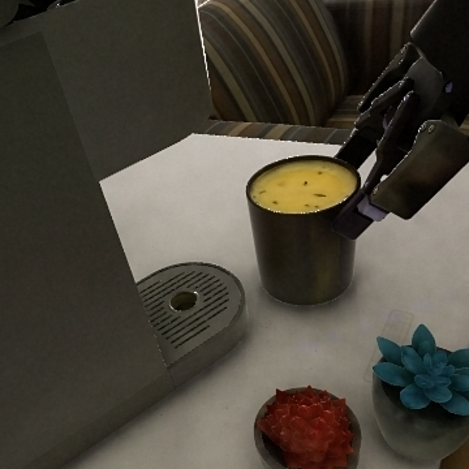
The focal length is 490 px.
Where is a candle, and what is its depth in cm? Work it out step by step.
Position in the image: (314, 186)
Edges: (303, 155), (303, 306)
Apparent size = 306 − 155 = 151 px
Real size ≈ 13.0 cm
Distance = focal length × real size ÷ apparent size = 490 × 13.0 ÷ 151 = 42.2 cm
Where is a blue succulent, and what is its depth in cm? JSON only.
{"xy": [429, 418], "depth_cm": 27.7}
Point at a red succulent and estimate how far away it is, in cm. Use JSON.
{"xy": [319, 448], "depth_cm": 26.3}
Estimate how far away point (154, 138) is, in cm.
26.8
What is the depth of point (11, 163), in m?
0.233
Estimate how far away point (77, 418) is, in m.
0.340
